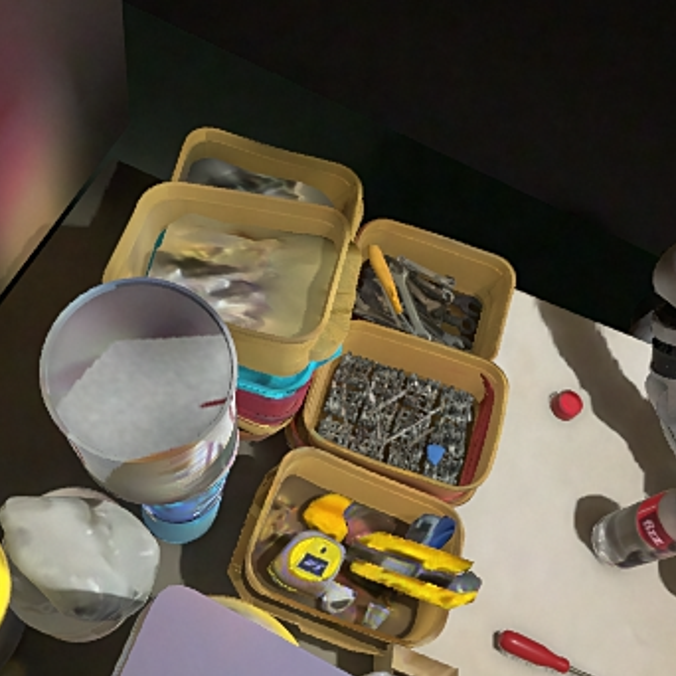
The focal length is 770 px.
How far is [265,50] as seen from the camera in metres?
2.132

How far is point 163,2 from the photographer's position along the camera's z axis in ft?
7.002

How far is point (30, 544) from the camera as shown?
518mm

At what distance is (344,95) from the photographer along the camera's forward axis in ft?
6.947

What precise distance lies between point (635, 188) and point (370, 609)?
5.715 ft

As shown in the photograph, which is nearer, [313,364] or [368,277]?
[313,364]

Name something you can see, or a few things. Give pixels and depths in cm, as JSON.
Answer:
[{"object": "crumpled plastic bag", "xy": [66, 570], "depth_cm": 51.7}]

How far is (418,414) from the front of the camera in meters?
0.898

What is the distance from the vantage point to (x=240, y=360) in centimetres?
68.1

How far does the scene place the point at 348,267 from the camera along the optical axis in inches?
28.50

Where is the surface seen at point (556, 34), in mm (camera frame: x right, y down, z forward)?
(638, -892, 2373)

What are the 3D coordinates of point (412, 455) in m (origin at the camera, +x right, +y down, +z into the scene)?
(0.080, 0.129, 0.850)

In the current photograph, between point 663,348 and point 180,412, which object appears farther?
point 663,348

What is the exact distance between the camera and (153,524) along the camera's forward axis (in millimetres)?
802

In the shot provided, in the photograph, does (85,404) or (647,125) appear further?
(647,125)

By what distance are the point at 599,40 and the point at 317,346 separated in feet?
6.879

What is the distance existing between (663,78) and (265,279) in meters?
2.078

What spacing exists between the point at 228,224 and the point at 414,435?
312 mm
